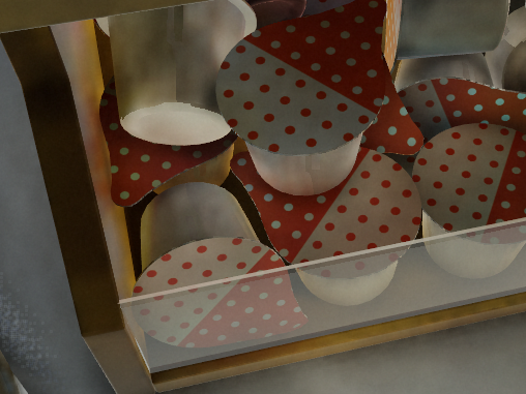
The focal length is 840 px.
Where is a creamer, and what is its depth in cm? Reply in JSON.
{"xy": [280, 92], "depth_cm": 17.2}
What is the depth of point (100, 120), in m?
0.197
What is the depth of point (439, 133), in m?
0.203
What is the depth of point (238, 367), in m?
0.200
